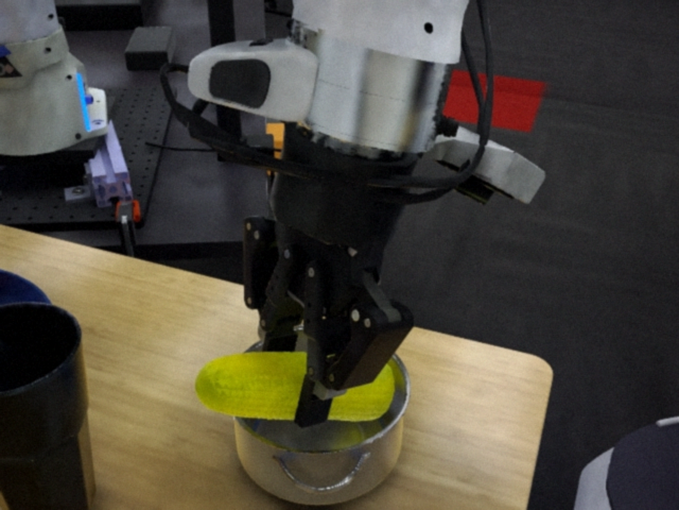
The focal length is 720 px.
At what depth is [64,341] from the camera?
0.425 meters

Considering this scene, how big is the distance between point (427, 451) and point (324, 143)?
24.3 centimetres

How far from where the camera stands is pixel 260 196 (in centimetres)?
99.1

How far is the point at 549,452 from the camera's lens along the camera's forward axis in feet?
5.147

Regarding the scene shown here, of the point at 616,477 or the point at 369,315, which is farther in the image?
the point at 616,477

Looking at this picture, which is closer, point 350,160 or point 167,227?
point 350,160

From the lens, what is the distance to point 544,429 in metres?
1.622

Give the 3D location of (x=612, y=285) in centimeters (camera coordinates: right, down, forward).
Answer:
(78.5, 8.7, 208.2)

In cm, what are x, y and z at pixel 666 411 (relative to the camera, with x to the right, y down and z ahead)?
(75.6, 36.2, 167.4)

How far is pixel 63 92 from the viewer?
0.925 metres

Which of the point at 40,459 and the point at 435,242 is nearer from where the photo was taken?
the point at 40,459

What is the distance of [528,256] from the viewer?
7.204ft

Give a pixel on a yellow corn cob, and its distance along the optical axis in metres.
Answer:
(227, 380), 0.405 metres

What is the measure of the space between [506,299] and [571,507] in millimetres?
683

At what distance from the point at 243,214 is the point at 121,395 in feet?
1.445

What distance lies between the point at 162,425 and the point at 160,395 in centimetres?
3.1

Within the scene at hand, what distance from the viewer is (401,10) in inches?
12.93

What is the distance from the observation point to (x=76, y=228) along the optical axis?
0.908m
